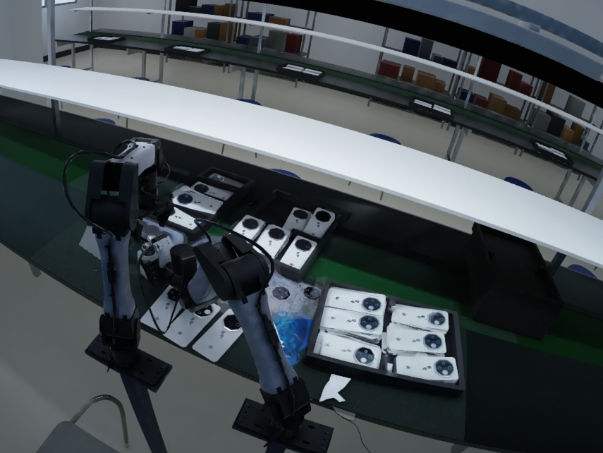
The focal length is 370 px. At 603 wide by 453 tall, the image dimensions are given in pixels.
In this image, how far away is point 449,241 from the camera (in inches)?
60.95

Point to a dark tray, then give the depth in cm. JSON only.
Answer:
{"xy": [402, 381], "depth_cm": 86.1}

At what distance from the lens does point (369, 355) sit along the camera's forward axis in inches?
36.07

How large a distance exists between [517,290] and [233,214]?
103.7cm

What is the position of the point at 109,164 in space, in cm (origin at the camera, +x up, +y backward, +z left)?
(11.5, -63.2, 36.0)

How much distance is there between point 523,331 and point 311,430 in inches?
32.29

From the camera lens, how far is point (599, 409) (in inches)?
32.95

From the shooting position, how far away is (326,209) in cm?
149.0

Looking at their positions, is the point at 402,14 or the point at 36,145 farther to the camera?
the point at 36,145

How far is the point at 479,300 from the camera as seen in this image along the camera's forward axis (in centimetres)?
112.8

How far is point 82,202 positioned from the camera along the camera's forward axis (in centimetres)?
124.0

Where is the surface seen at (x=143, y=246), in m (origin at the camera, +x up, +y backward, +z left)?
(-0.059, -0.982, 0.440)

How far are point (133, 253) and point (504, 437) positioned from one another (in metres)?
1.194

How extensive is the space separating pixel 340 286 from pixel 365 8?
2.519 ft

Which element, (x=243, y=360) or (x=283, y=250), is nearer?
(x=243, y=360)

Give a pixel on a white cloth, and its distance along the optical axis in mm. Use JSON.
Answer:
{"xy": [334, 382], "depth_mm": 862}

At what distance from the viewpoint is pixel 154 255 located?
0.992 metres

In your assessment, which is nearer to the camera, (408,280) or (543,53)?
(543,53)

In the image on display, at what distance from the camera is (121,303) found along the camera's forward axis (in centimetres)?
69.1
